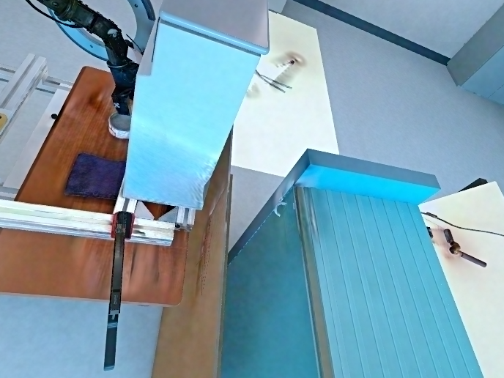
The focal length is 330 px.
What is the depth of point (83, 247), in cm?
66.0
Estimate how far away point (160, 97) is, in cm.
48.9
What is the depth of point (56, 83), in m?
0.88
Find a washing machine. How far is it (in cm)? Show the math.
Location: (189, 90)
Edges: (142, 58), (245, 94)
Span in pixels = √((245 − 142)² + (94 − 58)²) = 109 px
Actual span ≈ 15.5 cm
Depth = focal length × actual span / span in pixels = 330 × 15.5 / 109 = 46.9 cm
